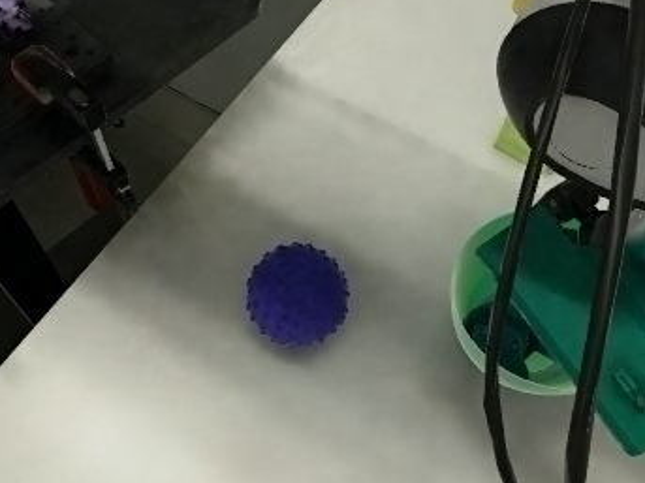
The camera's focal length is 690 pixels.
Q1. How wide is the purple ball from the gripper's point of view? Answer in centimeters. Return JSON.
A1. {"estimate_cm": 8.0}

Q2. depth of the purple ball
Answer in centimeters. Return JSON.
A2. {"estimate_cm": 52.6}

